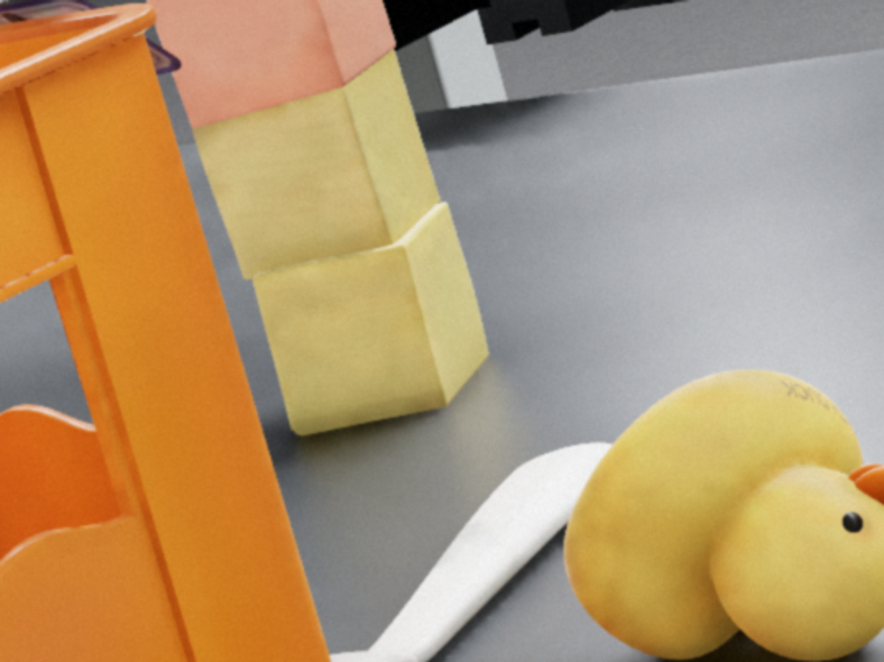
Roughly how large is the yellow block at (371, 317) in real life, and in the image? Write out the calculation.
Physical size ≈ 3.5 cm
Edge pixels: (354, 253), (397, 416)
Size in the image = sqrt((397 - 354)^2 + (416 - 253)^2) = 169 px
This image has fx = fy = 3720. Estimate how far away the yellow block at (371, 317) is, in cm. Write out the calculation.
Distance = focal length * physical size / size in the image = 3720 * 3.5 / 169 = 77.0 cm
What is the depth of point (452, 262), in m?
0.775
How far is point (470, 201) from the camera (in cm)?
94.3
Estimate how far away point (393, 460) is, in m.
0.732
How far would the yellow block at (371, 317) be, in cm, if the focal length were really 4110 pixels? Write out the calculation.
Distance = focal length * physical size / size in the image = 4110 * 3.5 / 169 = 85.1 cm
